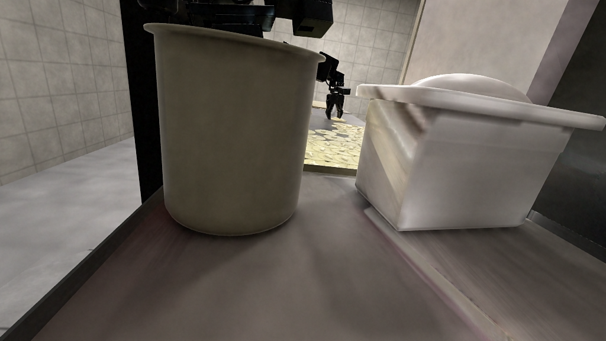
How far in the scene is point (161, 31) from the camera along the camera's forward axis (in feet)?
0.703

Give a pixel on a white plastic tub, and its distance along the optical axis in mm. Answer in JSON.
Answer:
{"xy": [427, 144], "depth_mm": 290}

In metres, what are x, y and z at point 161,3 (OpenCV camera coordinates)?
(-0.292, -0.346, 0.497)

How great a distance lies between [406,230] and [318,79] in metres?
1.024

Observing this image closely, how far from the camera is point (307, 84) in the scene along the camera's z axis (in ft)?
0.849

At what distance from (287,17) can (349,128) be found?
0.817 metres

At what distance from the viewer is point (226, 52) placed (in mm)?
204

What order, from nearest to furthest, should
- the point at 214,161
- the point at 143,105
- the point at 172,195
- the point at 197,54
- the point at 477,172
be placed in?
the point at 197,54
the point at 214,161
the point at 172,195
the point at 477,172
the point at 143,105

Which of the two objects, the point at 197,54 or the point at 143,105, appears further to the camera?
the point at 143,105

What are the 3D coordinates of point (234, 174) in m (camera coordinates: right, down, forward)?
(-0.070, 0.004, 0.243)

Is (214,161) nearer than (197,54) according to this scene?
No

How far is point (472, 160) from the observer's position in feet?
1.034

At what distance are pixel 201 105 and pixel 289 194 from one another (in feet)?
0.456

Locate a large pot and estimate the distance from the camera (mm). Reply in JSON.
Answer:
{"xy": [246, 181], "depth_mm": 249}

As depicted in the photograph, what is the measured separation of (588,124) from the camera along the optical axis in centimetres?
31.4

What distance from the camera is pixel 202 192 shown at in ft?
0.816

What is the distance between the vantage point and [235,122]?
0.739 ft

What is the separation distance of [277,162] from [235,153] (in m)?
0.046

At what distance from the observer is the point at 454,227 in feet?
1.168
